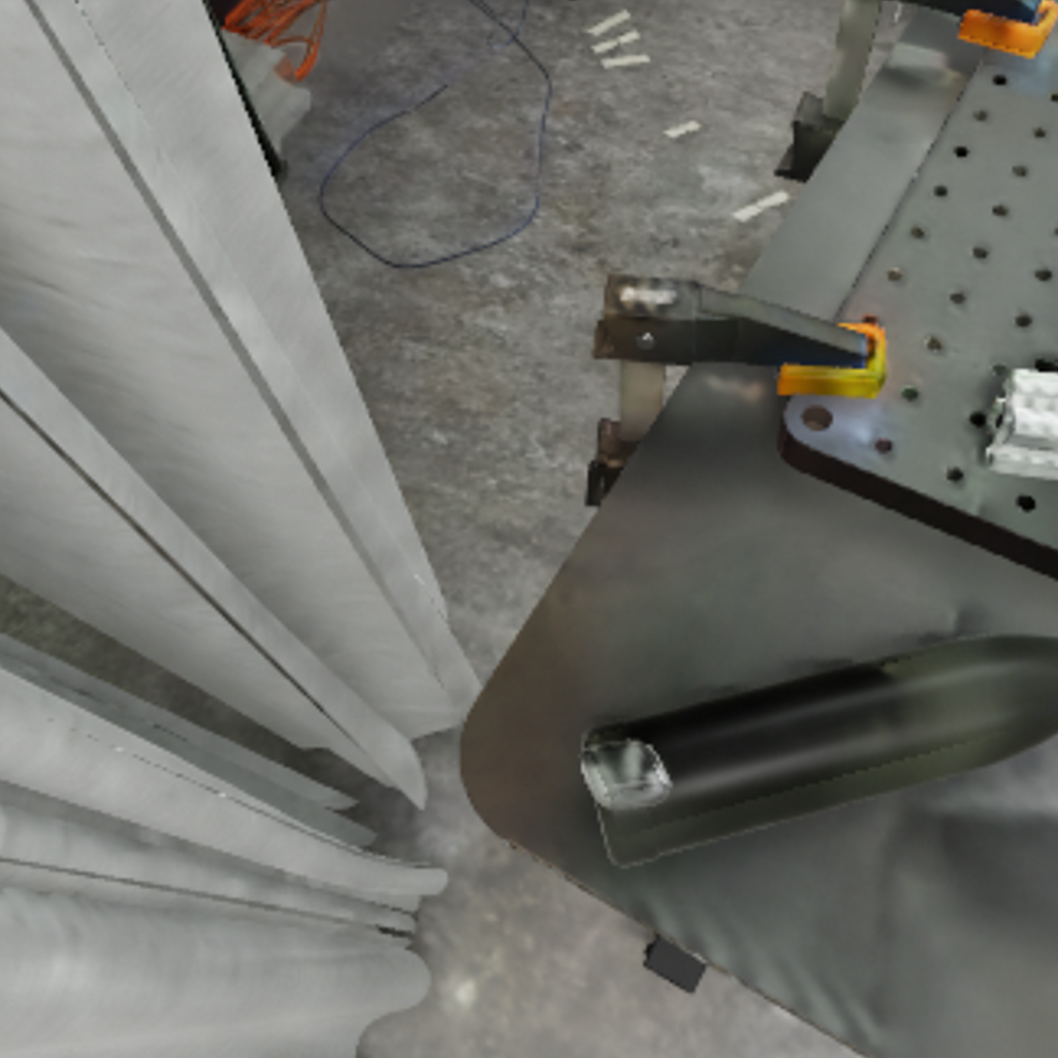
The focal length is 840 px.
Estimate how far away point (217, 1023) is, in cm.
59.0
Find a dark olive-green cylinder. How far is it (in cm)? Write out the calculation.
Position in the image: (948, 684)
Edge pixels: (826, 671), (858, 801)
Span in pixels = sqrt((858 - 826)^2 + (801 - 671)^2) = 134 px
Physical span: about 3.7 cm
Depth = focal length * physical span / span in pixels = 840 * 3.7 / 134 = 23.2 cm
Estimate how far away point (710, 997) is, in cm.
110.5
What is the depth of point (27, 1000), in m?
0.392
